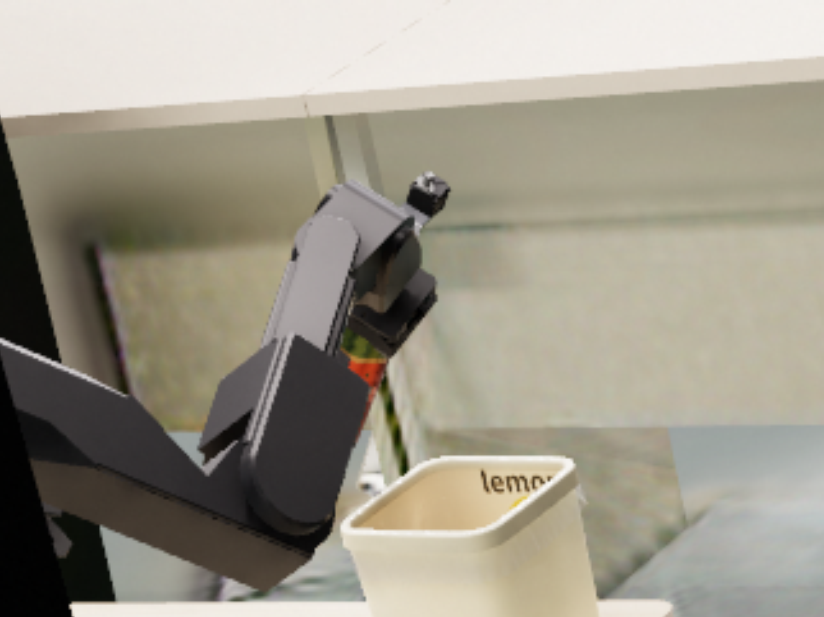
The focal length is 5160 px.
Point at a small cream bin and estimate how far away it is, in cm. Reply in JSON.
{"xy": [505, 556], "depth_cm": 415.5}
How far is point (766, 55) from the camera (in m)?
5.335
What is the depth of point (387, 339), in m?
4.141
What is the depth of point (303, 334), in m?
3.942
